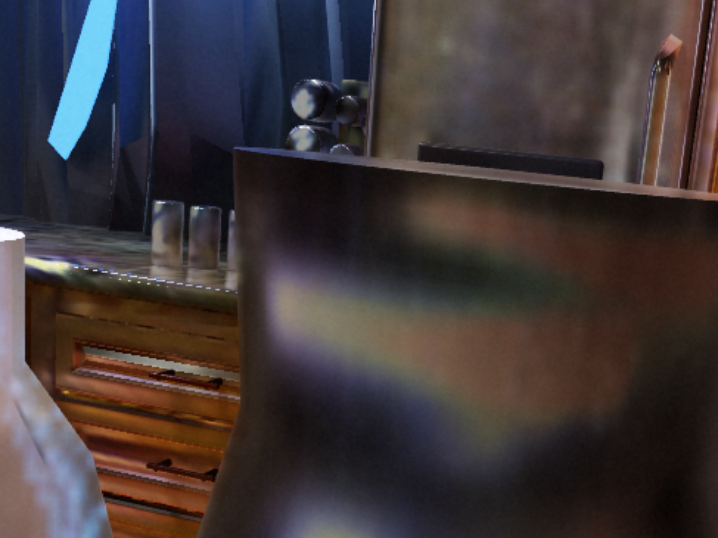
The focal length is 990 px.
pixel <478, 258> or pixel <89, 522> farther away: pixel <89, 522>
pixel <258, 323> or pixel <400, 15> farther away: pixel <400, 15>
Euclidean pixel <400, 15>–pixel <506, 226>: 113 cm
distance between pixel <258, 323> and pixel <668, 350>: 5 cm
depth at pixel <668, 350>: 10 cm
